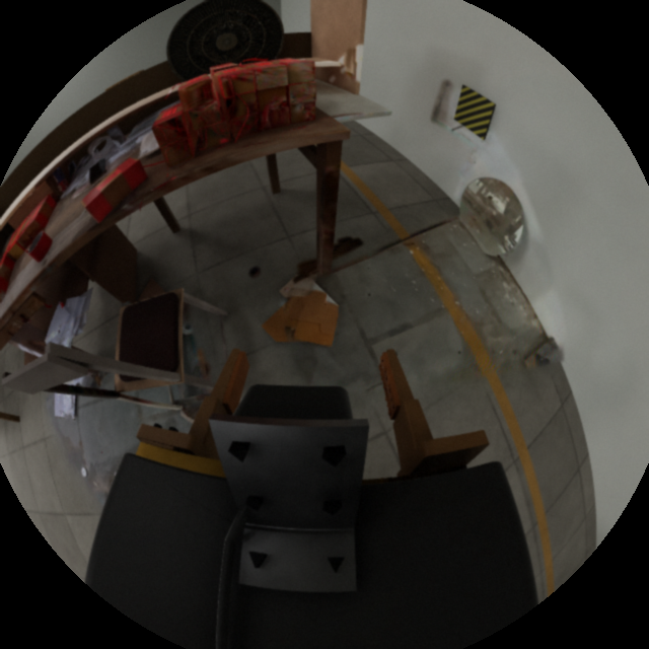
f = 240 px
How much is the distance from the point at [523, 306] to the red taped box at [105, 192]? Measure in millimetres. The distance is about 2047 mm.
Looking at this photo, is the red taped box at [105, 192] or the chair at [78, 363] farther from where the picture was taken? It would be the red taped box.
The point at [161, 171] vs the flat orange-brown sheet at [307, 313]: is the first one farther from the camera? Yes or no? No
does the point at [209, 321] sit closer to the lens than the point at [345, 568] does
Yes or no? No
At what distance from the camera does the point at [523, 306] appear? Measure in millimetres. About 1216 mm.
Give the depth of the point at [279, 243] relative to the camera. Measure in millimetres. Roughly 1312 mm from the viewpoint.
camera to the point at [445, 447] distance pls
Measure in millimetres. About 67 mm.
